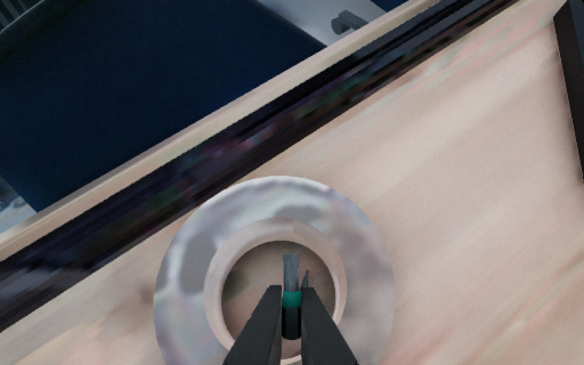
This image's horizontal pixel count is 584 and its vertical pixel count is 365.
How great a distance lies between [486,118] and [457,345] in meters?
0.133

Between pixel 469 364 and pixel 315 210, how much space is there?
103 millimetres

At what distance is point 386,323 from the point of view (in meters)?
0.135

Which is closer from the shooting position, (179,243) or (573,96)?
(179,243)

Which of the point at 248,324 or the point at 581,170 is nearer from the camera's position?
the point at 248,324

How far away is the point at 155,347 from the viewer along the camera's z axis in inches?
6.56

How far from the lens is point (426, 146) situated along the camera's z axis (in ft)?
0.687

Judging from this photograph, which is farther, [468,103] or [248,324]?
[468,103]

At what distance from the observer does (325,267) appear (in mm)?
182

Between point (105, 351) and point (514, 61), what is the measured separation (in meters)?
0.292

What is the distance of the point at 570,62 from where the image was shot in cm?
22.1

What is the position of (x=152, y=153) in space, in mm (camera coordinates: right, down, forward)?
(-81, -17, 206)

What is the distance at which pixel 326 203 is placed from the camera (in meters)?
0.154

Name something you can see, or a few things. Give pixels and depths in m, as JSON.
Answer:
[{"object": "clear round cylinder", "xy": [202, 333], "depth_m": 0.133}]

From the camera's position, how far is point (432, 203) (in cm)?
19.6

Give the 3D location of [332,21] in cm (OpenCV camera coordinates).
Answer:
(14.7, -58.4, 128.7)

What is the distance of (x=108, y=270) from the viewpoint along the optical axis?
18.0 cm

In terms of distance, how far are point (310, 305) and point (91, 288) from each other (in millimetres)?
128
